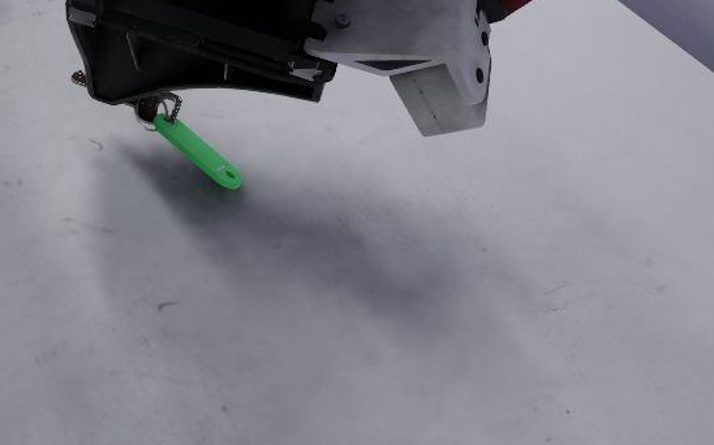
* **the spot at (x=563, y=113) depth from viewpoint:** 482 mm
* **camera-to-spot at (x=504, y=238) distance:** 395 mm
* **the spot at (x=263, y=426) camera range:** 301 mm
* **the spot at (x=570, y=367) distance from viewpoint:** 344 mm
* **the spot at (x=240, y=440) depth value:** 296 mm
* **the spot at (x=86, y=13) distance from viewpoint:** 283 mm
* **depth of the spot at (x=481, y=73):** 306 mm
